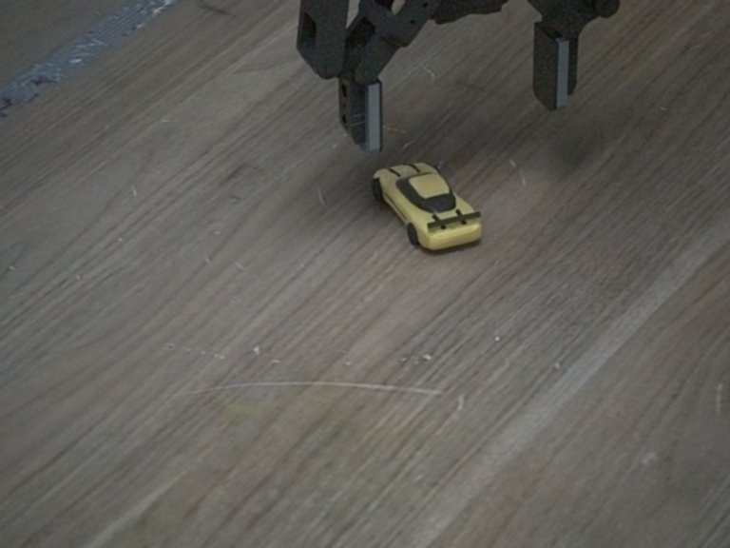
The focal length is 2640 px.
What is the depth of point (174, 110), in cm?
132.0
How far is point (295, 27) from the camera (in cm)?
139.3
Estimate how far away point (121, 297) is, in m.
1.181
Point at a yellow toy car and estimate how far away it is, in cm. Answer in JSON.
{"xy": [415, 185], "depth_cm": 122.2}
